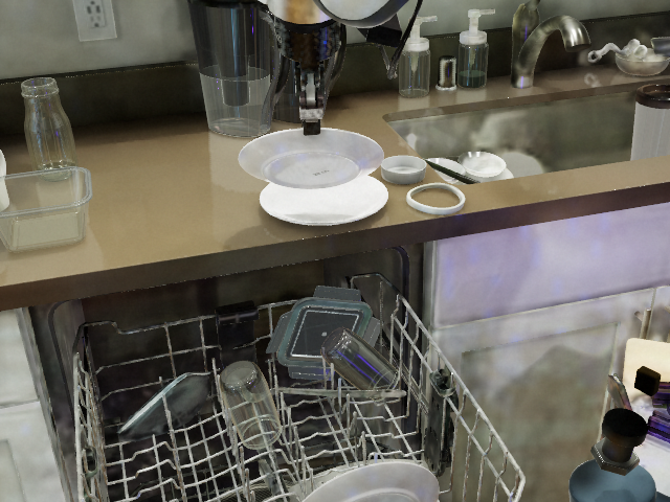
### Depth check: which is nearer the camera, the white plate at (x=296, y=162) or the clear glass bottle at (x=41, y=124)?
the white plate

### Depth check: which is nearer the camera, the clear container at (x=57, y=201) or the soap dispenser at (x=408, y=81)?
the clear container

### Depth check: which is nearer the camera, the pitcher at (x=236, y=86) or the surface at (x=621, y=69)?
the pitcher at (x=236, y=86)

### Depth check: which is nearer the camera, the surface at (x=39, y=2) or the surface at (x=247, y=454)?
the surface at (x=39, y=2)

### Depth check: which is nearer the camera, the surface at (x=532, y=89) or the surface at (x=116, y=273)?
the surface at (x=116, y=273)

